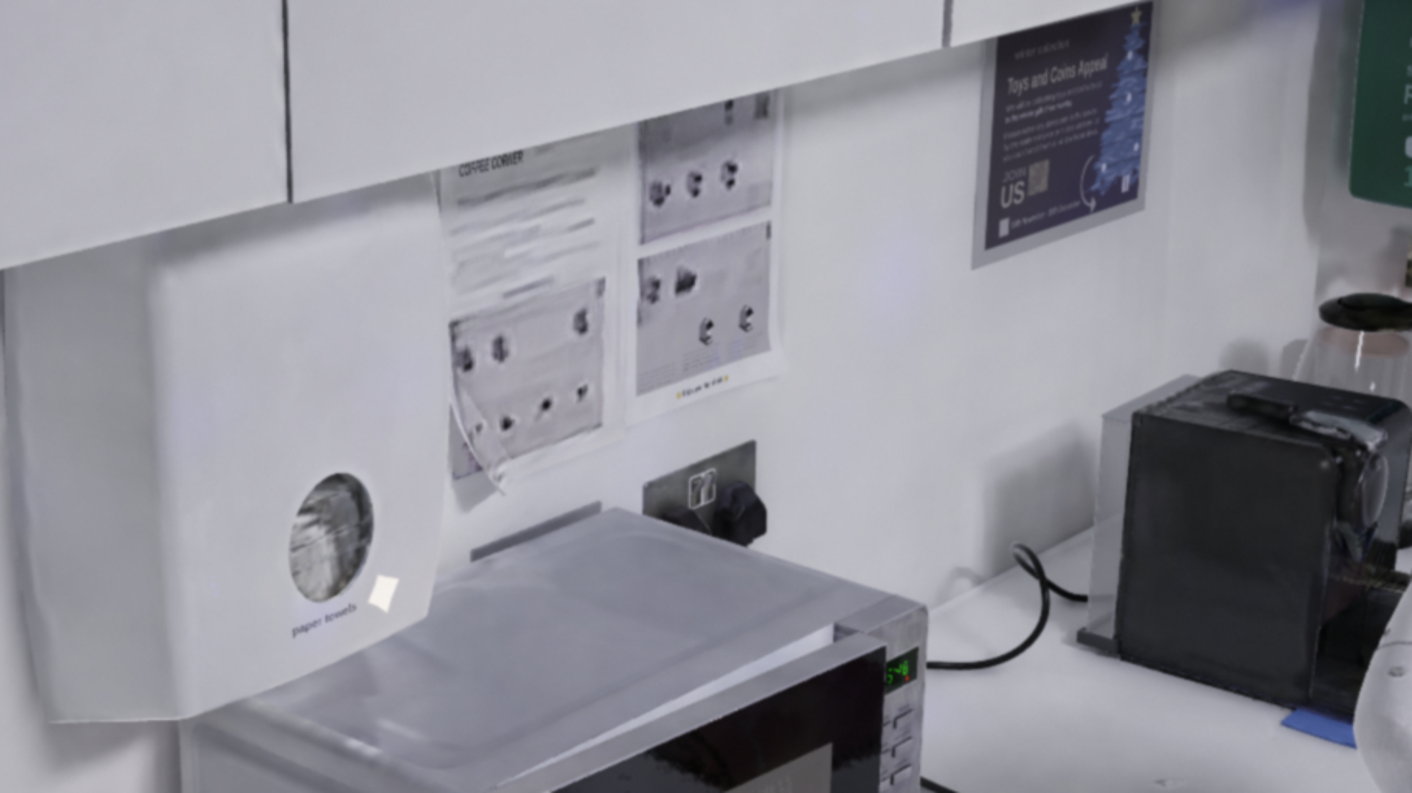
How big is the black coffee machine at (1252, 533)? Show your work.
True size ≈ 28.7 cm
Edges: (1214, 687), (1291, 380)
Size in the image = √((1291 − 1214)² + (687 − 380)²) = 317 px
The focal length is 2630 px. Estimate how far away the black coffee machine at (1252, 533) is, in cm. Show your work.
Depth = focal length × true size / size in the image = 2630 × 28.7 / 317 = 238.1 cm
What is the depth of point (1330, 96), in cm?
293.1
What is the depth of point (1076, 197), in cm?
252.3
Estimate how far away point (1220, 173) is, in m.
2.758
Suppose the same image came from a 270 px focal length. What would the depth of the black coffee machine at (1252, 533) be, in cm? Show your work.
Depth = focal length × true size / size in the image = 270 × 28.7 / 317 = 24.4 cm
